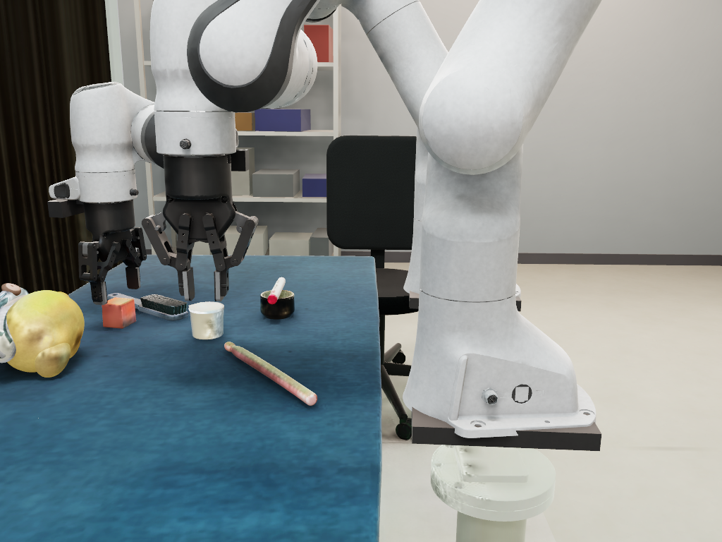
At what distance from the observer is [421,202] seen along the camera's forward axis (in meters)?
1.201

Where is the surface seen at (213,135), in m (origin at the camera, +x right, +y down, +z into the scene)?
(-0.160, -0.147, 0.705)

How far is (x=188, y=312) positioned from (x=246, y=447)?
508 millimetres

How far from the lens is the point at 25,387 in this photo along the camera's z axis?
0.844m

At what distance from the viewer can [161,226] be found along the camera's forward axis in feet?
2.493

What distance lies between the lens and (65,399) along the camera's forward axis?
0.812m

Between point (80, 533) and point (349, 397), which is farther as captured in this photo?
point (349, 397)

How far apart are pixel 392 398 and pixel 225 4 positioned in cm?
186.6

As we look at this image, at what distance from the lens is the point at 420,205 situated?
120.4 centimetres

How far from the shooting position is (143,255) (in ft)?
3.685

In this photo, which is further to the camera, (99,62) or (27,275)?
(99,62)

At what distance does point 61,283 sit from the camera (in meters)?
1.807

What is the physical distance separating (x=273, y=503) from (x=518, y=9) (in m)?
0.520

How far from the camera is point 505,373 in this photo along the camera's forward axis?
71.2cm

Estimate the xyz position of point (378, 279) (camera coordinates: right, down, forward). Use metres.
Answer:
(0.066, 0.034, 2.487)

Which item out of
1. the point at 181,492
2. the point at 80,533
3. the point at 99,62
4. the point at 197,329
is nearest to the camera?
the point at 80,533

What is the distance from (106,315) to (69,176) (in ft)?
2.924
